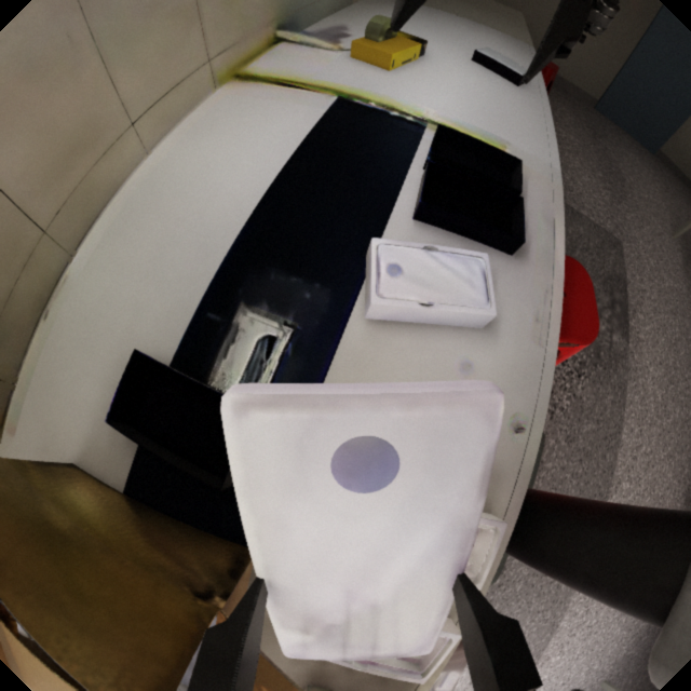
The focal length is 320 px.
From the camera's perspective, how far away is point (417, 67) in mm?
635

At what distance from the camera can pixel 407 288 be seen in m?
0.386

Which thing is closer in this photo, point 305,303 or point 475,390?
point 475,390

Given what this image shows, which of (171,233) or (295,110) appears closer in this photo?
(171,233)

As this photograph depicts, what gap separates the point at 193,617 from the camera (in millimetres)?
152

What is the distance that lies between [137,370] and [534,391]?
550 mm

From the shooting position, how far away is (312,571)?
0.297 feet

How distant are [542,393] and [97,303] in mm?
695

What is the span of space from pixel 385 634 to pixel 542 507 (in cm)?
40.7

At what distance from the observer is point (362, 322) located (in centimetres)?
41.9

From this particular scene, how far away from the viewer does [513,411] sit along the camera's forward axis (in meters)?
0.399

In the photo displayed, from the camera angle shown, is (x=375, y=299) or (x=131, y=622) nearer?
(x=131, y=622)

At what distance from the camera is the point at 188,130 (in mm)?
512

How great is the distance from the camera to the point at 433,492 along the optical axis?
0.084 m

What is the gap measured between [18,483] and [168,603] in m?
0.206

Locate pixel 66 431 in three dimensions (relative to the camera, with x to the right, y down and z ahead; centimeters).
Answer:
(-42.1, 12.9, 34.4)

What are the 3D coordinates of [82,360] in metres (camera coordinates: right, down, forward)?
(-0.400, 0.022, 0.375)
